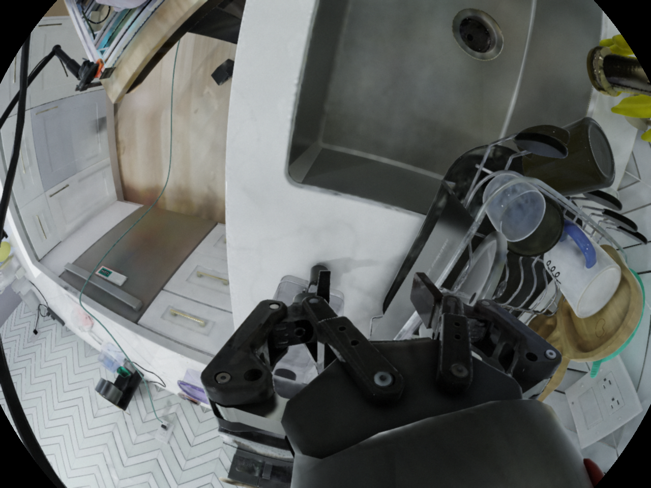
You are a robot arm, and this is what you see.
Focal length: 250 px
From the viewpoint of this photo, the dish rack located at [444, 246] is 21 centimetres away.
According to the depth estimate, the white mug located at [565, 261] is 20 centimetres from the camera.
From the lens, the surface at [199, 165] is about 128 centimetres away.
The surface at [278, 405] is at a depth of 7 centimetres.
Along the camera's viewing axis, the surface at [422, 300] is 14 centimetres out.
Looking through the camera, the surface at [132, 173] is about 135 centimetres away.
